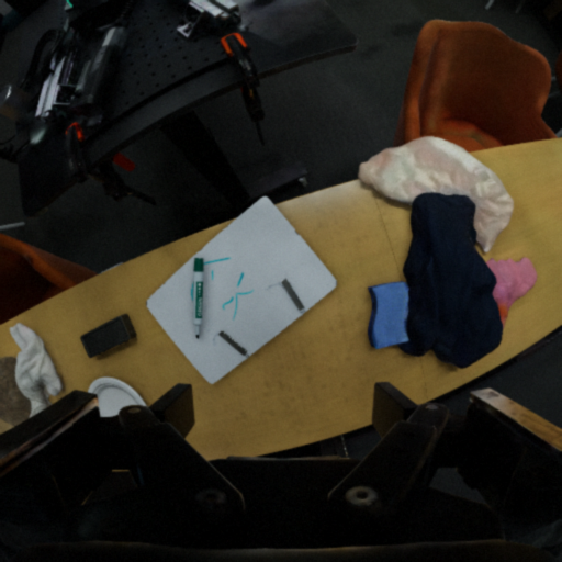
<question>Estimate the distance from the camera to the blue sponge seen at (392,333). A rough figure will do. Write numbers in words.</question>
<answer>forty-seven centimetres</answer>
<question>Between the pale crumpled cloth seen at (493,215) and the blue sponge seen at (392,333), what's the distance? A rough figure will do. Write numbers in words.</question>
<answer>thirty centimetres</answer>
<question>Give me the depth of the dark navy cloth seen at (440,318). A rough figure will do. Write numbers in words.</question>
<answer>forty-four centimetres</answer>
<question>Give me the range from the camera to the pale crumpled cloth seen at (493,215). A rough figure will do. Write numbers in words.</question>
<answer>forty-three centimetres</answer>
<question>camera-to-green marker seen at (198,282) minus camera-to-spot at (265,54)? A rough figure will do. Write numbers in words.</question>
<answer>sixteen centimetres</answer>
